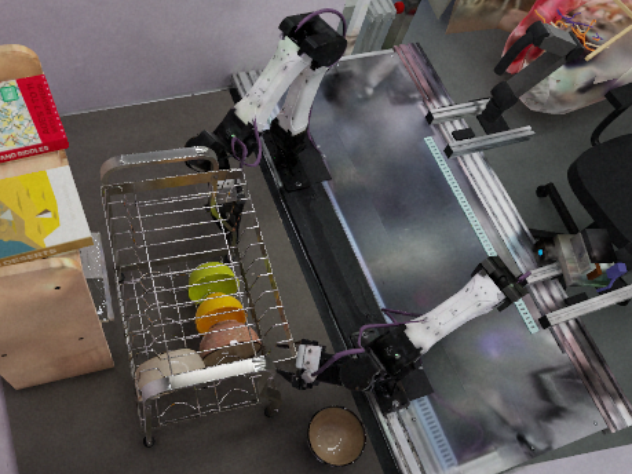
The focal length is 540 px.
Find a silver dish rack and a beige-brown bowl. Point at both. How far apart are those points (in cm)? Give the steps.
Silver dish rack: at (175, 155), depth ~ 89.7 cm
Beige-brown bowl: at (336, 429), depth ~ 117.7 cm
Offset across the image ~ 59.7 cm
Depth offset = 117.7 - 89.7 = 28.0 cm
Straight-line distance = sqrt(offset across the image**2 + depth offset**2) = sqrt(59.7**2 + 28.0**2) = 65.9 cm
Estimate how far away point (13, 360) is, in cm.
97.1
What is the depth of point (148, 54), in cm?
138.7
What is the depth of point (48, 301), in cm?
80.4
